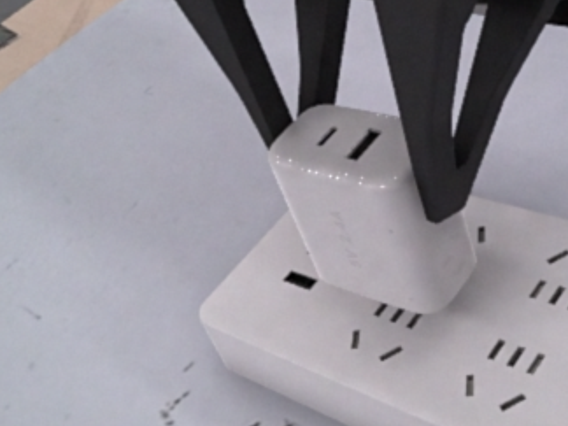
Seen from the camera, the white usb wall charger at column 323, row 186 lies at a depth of 25.4 cm.
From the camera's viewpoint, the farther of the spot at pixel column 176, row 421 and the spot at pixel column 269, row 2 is the spot at pixel column 269, row 2.
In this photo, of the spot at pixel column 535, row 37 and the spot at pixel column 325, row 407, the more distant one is the spot at pixel column 325, row 407.
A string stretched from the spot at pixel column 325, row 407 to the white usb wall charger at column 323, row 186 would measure 8.7 cm.
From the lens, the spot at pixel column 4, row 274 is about 42.6 cm away.
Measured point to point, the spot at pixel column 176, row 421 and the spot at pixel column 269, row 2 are 28.6 cm apart.
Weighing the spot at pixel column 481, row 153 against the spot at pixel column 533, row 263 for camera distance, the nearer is the spot at pixel column 481, row 153.
